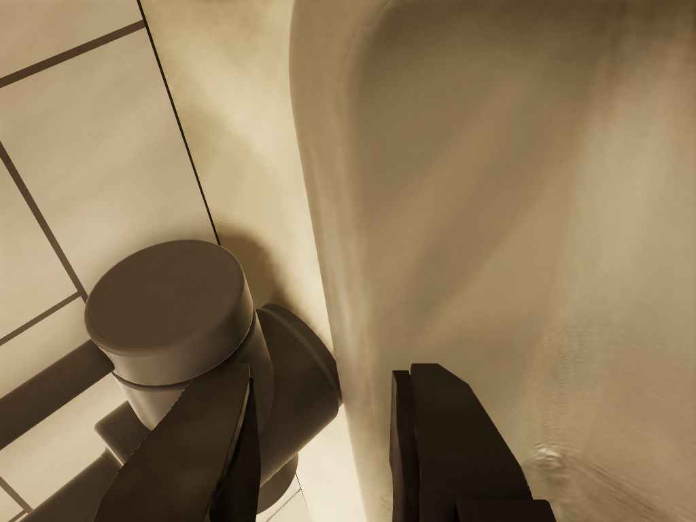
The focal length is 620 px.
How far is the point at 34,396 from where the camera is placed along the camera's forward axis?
10.9cm

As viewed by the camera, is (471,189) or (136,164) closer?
(471,189)

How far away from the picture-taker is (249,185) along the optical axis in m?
0.133

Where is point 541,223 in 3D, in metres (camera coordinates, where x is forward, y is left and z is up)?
(0.141, -0.044, 0.008)

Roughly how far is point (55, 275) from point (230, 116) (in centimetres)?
5.3

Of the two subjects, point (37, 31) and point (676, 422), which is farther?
point (676, 422)

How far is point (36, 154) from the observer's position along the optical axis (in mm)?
121

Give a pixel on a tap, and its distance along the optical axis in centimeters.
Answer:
(172,303), 11.9 centimeters

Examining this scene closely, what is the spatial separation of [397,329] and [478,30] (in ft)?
0.199

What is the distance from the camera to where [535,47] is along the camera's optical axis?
106mm

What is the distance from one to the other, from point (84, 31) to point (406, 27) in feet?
0.229

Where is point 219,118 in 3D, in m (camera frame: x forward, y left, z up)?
(0.126, 0.026, 0.029)

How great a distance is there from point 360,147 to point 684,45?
0.071 meters

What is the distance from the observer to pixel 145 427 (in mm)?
133

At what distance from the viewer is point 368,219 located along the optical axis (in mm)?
104

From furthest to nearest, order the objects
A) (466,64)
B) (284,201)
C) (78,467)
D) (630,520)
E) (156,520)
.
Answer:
(630,520), (78,467), (284,201), (466,64), (156,520)

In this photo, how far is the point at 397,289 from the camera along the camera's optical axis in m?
0.120

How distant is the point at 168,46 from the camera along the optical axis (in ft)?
0.409
